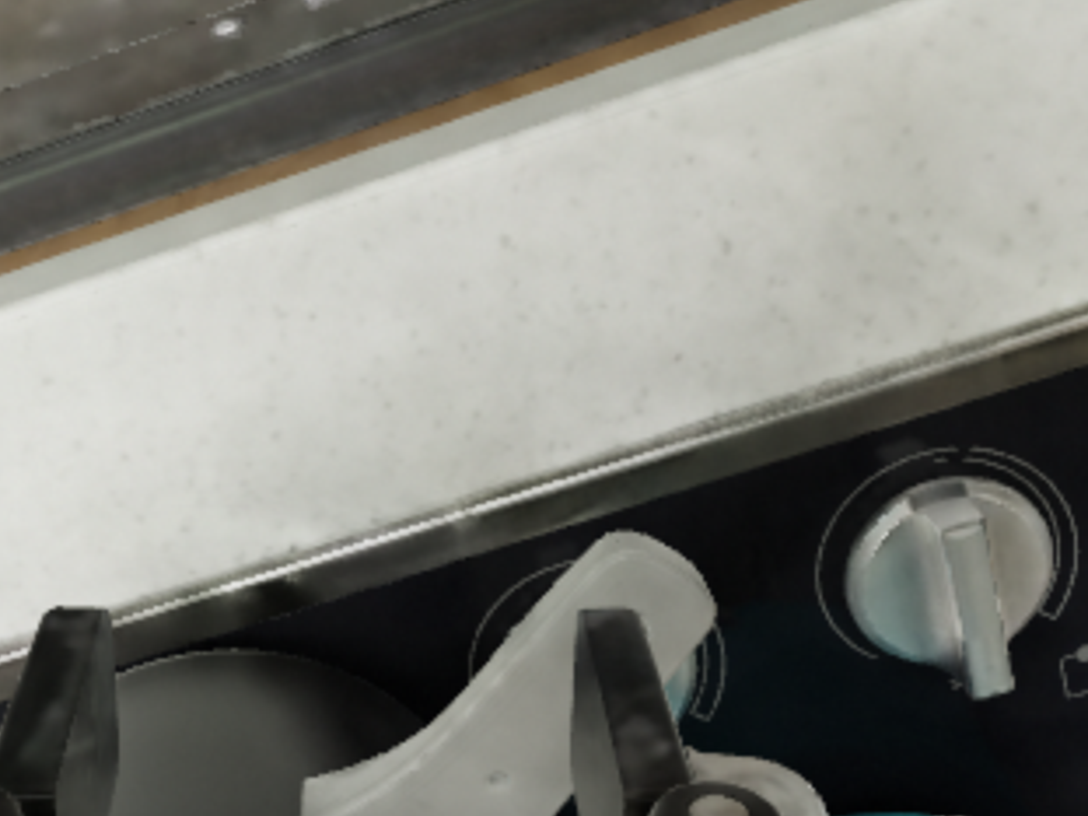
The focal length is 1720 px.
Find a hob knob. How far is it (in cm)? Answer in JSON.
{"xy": [918, 551], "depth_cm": 34.3}
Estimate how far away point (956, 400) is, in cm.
34.0
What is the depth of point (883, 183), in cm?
32.7
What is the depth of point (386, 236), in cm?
32.9
